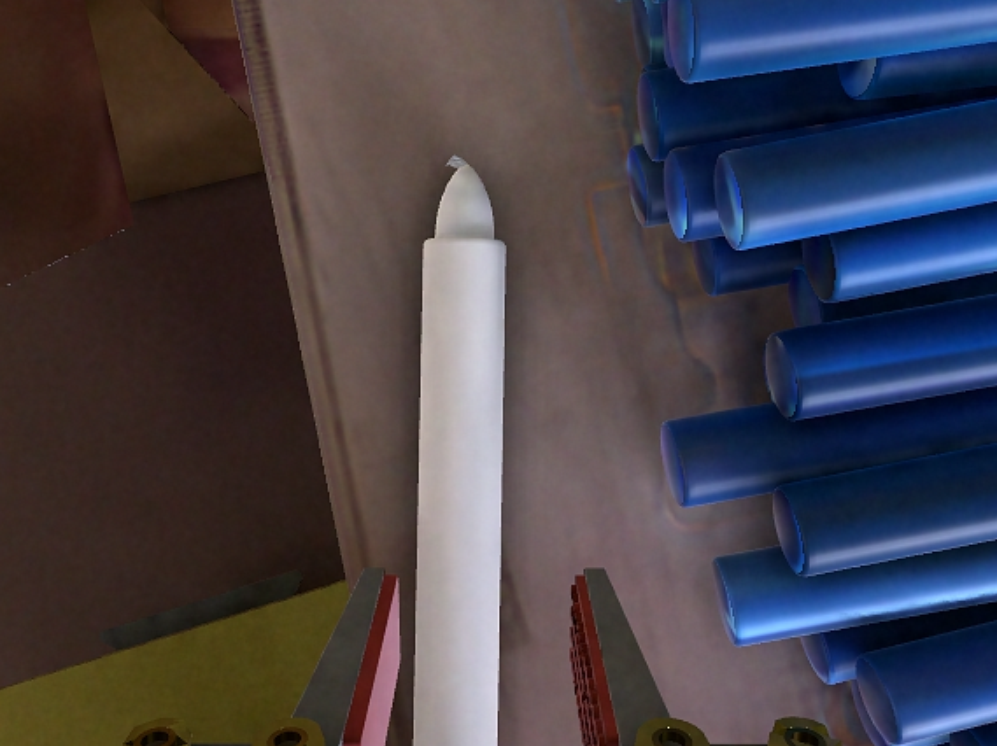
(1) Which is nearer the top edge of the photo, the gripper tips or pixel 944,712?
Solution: The gripper tips are nearer the top of the photo than pixel 944,712.
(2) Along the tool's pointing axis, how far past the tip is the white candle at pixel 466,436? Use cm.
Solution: Roughly 4.9 cm.
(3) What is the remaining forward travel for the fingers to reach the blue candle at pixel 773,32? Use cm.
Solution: Around 1.1 cm forward.
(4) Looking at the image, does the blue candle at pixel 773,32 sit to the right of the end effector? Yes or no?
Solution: Yes.
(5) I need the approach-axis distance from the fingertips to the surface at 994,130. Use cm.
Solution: The surface at 994,130: 2.2 cm.
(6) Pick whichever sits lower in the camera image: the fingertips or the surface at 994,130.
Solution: The fingertips are lower in the camera image.
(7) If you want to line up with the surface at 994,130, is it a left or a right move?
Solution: Hmm, right.
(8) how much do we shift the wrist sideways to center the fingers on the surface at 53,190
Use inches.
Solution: Best guess: 9.5 in to the left.
